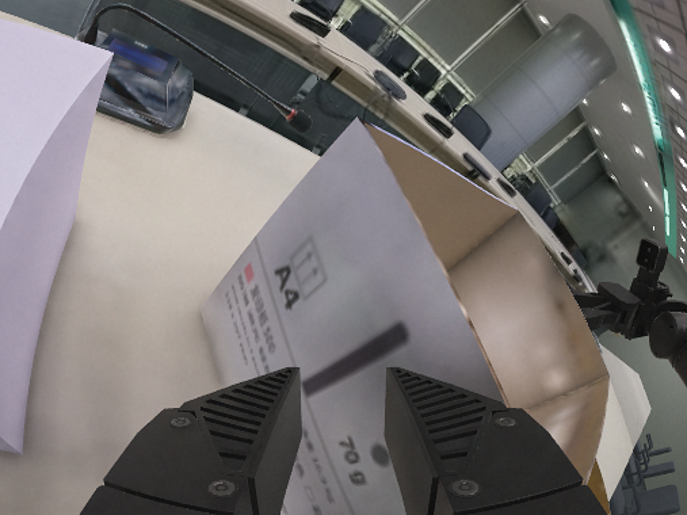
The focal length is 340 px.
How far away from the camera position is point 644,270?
0.41 m

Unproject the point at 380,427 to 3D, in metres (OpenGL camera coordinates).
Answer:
(0.017, -0.080, -0.146)

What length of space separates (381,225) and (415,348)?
5.7 centimetres

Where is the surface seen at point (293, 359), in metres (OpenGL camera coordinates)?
(-0.030, -0.061, -0.196)

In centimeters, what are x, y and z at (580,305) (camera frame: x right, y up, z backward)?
(38.5, -7.8, -45.9)

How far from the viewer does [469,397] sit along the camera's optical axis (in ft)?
0.27

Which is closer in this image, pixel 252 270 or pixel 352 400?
pixel 352 400

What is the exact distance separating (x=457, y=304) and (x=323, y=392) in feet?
0.30

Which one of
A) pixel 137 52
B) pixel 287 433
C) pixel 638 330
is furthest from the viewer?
pixel 638 330

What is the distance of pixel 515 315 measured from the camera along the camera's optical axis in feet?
1.32

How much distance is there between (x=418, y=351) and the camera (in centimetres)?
13.5

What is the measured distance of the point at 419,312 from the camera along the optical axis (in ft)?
0.45

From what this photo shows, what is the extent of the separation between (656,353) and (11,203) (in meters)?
0.69

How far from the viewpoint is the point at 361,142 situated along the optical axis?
0.17m

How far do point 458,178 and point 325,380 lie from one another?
0.19 metres

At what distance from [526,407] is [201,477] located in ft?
1.49

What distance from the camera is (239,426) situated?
0.07 m

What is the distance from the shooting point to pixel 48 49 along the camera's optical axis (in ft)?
0.37

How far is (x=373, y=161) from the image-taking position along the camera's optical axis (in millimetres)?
163

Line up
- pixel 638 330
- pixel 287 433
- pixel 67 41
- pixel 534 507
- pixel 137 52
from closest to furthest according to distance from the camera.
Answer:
1. pixel 534 507
2. pixel 287 433
3. pixel 67 41
4. pixel 137 52
5. pixel 638 330

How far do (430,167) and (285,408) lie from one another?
20.3cm

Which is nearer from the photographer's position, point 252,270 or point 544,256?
point 252,270
